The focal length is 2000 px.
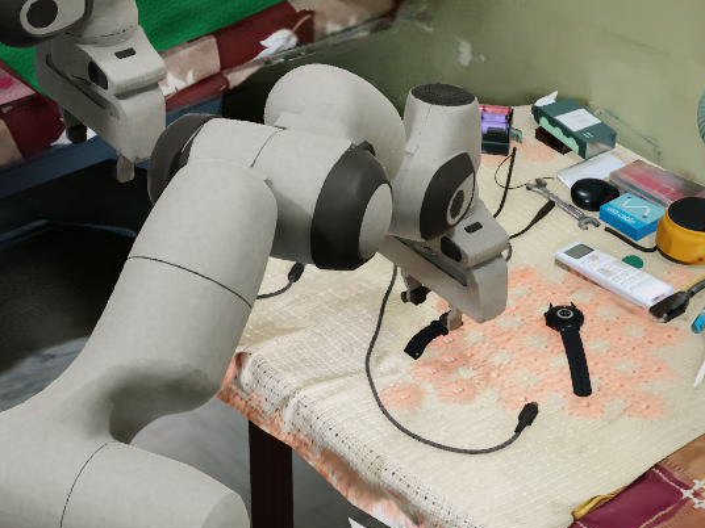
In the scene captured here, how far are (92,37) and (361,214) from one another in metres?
0.432

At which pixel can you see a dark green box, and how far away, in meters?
(601, 137), 2.594 meters

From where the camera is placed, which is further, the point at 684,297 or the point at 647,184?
the point at 647,184

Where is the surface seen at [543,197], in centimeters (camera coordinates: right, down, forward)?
(24.4, -8.5, 254.8)

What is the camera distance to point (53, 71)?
206.9 cm

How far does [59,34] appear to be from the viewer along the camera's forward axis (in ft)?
6.296

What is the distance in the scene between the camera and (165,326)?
156.4cm

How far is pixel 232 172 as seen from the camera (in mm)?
1613

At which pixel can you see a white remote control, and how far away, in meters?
[610, 273], 2.386 meters

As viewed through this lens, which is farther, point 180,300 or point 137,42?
point 137,42

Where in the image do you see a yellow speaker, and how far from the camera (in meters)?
(693, 237), 2.402 meters

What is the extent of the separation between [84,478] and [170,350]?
4.71 inches

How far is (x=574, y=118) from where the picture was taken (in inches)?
103.54

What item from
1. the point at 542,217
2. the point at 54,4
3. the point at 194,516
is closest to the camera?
the point at 194,516

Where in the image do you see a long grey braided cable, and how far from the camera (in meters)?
(526, 414), 2.176 meters

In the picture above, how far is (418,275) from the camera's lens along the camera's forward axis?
2.259m

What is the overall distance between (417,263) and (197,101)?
657 millimetres

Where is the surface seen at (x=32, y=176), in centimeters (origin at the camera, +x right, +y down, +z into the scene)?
(-43.1, -11.8, 268.1)

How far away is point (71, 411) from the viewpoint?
1558 millimetres

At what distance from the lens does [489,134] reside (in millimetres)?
2614

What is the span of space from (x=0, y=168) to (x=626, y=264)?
2.763ft
